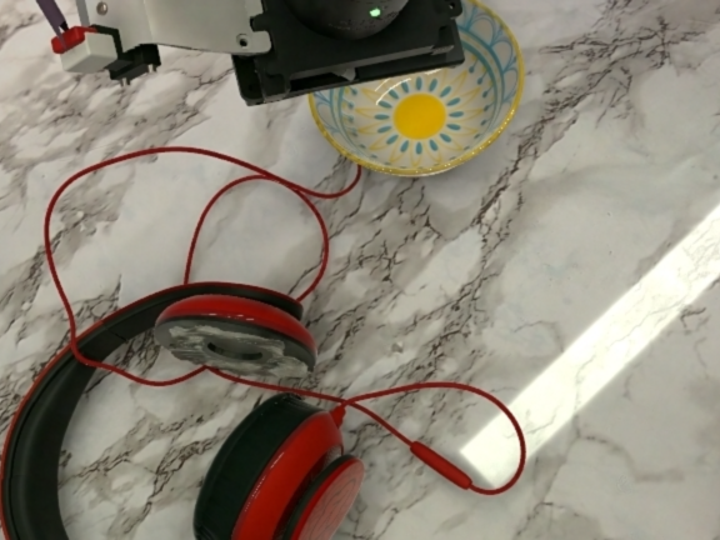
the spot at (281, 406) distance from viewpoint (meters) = 0.461
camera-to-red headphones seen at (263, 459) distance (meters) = 0.435
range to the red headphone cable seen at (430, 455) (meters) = 0.508
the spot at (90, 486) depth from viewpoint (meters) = 0.530
